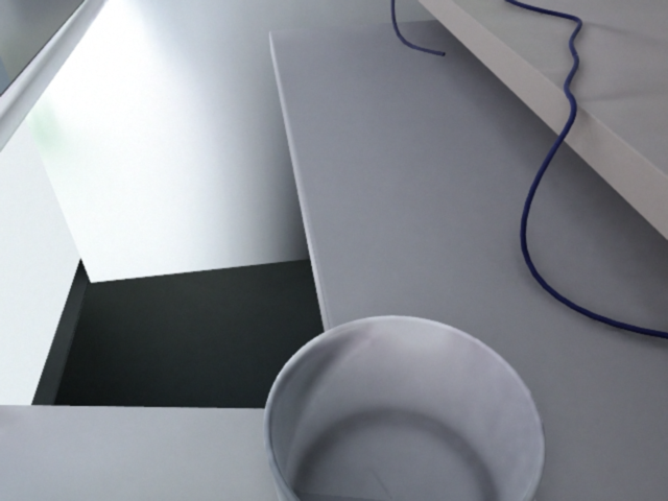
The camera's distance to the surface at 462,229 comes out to 356 mm.
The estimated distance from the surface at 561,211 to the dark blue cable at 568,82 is 90 mm.
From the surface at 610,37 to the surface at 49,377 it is 1106 mm.
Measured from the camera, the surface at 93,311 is 1230 mm away.
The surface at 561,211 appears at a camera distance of 370 mm.
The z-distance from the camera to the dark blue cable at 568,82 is 317 mm.
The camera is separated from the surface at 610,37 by 392 mm.
